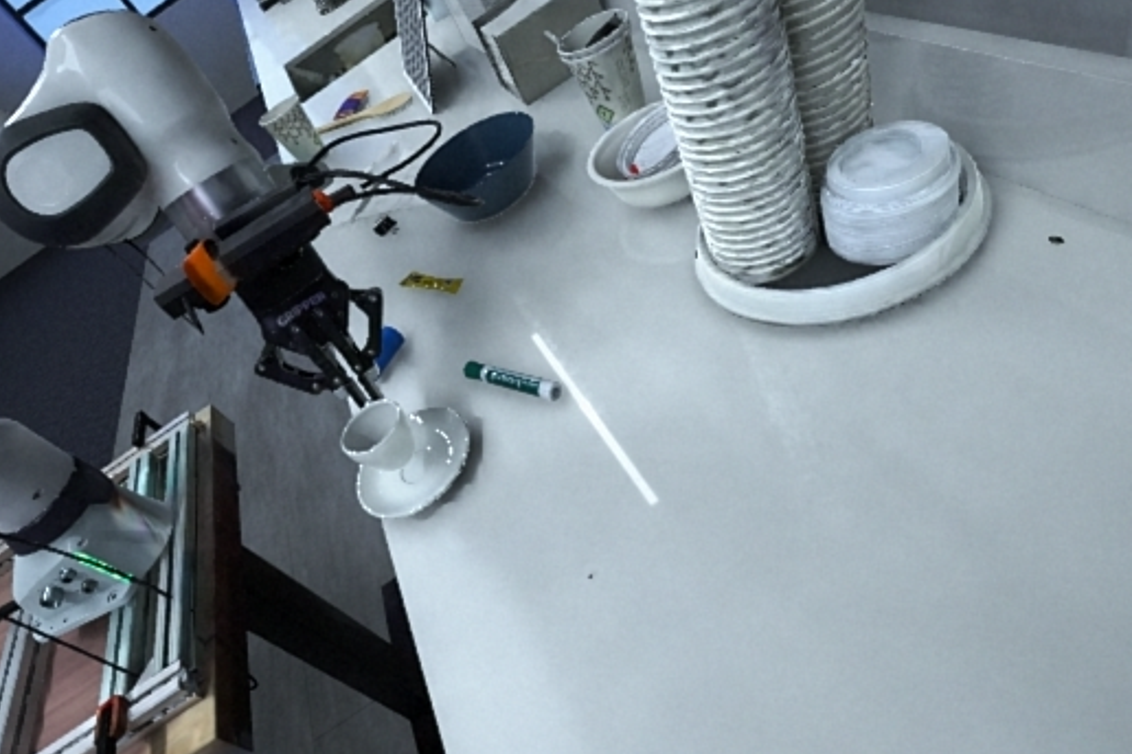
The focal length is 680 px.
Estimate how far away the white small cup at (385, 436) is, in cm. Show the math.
Physical span ≈ 6.4 cm
Edge pixels: (351, 419), (414, 451)
Apparent span = √((414 - 351)² + (451 - 419)²) = 71 px
Depth = focal length × physical span / apparent span = 680 × 6.4 / 71 = 61.3 cm
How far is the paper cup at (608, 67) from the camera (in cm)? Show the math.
Physical span ≈ 7.5 cm
Edge pixels: (579, 85), (635, 52)
Apparent span = √((635 - 579)² + (85 - 52)²) = 65 px
Depth = focal length × physical span / apparent span = 680 × 7.5 / 65 = 78.5 cm
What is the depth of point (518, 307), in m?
0.738
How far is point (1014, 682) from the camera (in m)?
0.344
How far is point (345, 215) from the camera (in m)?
1.111
